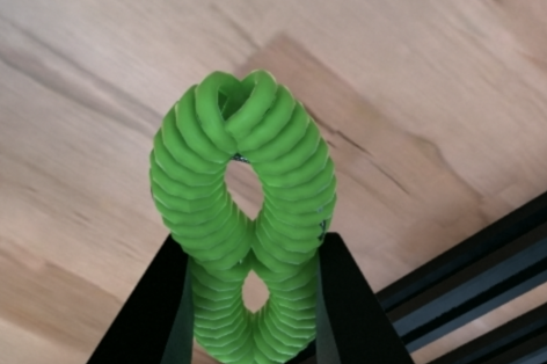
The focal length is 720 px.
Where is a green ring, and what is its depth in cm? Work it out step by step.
Location: (307, 181)
Opposite edges: (176, 240), (335, 192)
Apparent size = sqrt((335 - 176)^2 + (240 - 192)^2) = 166 px
True size ≈ 2.4 cm
Distance = focal length * true size / apparent size = 720 * 2.4 / 166 = 10.4 cm
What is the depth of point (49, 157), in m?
0.24
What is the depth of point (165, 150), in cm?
9.3
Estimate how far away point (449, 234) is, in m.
0.26
